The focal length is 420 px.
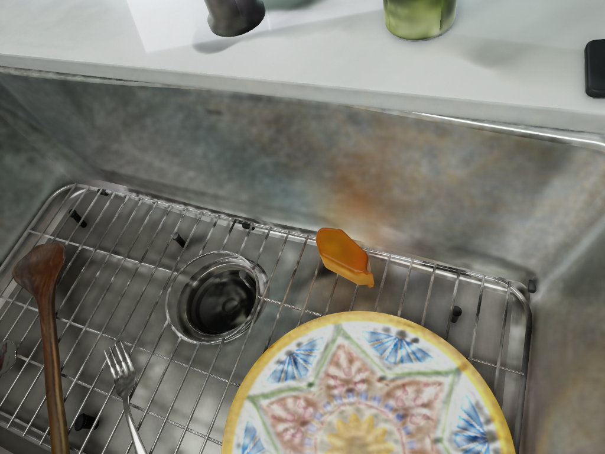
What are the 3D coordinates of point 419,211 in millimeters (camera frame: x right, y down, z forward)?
(122, -16, 435)

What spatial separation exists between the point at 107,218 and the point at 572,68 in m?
0.615

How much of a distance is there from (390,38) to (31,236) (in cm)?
59.4

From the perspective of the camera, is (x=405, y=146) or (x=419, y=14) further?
(x=405, y=146)

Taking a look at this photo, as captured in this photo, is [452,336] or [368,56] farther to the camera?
[452,336]

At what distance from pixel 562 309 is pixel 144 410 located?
1.412ft

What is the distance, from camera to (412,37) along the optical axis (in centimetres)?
34.2

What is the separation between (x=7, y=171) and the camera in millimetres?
590

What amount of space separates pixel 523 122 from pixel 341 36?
0.556 feet

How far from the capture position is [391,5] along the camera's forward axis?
1.082 feet

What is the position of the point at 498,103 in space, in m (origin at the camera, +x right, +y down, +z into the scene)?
(0.141, -0.089, 0.299)

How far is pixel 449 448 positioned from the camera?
1.234ft

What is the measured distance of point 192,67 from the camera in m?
0.389

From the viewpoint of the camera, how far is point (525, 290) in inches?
18.25

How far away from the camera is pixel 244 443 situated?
1.349ft

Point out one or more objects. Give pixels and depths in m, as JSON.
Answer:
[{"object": "fork", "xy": [127, 383], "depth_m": 0.468}, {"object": "sink rack", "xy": [92, 422], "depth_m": 0.481}, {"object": "orange block", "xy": [342, 255], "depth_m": 0.449}, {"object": "wooden spoon", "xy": [42, 278], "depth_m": 0.562}]

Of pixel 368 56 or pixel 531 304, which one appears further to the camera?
pixel 531 304

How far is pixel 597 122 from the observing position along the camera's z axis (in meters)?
0.285
